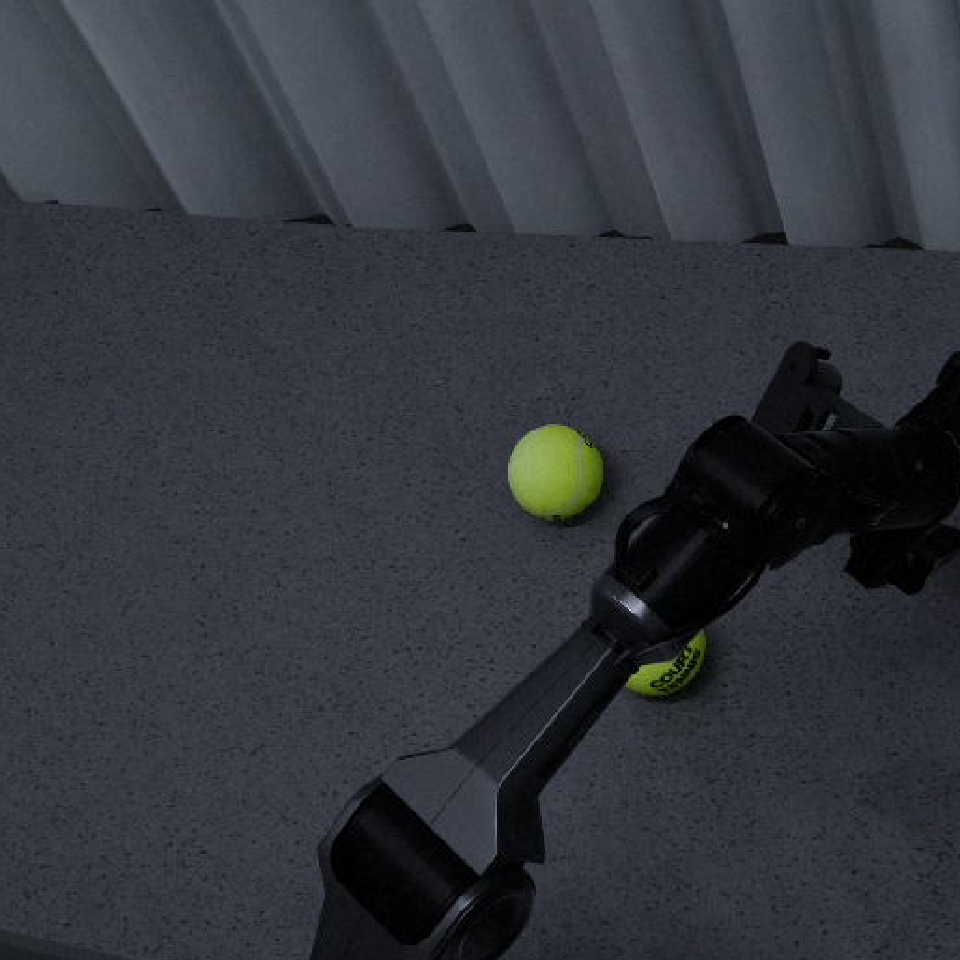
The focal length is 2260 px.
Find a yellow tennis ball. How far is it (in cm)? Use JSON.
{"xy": [564, 475], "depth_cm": 156.0}
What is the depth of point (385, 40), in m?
1.65
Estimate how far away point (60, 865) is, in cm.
152.8
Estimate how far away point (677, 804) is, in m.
1.46
